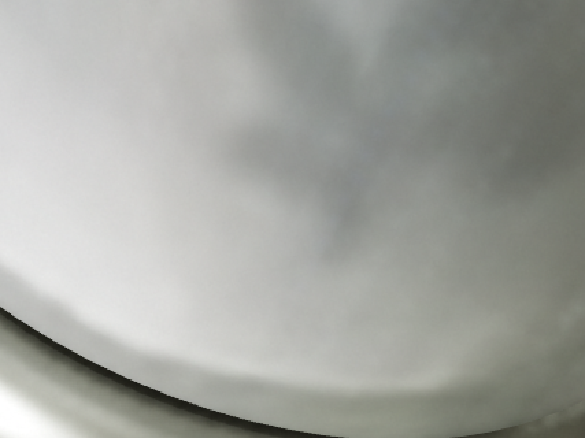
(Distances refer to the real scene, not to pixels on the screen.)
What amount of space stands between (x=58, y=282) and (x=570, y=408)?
6.7 cm

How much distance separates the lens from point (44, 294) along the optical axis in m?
0.082

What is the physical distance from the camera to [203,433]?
0.086m

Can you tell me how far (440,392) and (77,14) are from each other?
0.051 metres

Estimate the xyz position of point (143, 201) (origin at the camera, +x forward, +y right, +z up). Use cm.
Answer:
(7.0, -1.2, 0.1)

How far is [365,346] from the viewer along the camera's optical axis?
7.9 centimetres

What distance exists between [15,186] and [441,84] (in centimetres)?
4.0

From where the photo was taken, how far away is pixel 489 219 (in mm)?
68

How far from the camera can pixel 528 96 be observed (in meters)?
0.059

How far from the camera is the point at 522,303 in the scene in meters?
0.077

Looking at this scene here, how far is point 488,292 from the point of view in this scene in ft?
0.245

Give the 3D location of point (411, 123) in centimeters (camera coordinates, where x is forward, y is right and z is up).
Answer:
(6.1, 0.9, 0.7)

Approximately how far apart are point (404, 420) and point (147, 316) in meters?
0.030

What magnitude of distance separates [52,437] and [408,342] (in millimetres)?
35

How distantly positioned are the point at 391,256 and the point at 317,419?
2.5cm

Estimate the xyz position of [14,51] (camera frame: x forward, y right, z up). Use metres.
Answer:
(0.067, -0.022, 0.013)

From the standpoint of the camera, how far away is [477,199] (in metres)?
0.066

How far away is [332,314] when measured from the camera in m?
0.075
